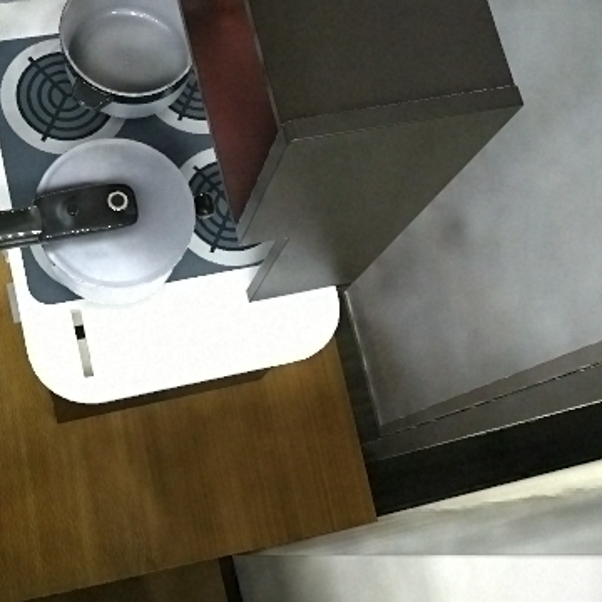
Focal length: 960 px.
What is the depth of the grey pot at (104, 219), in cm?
80.7
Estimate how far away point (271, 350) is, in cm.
86.8
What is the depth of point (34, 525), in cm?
128.7
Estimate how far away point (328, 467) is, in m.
1.38
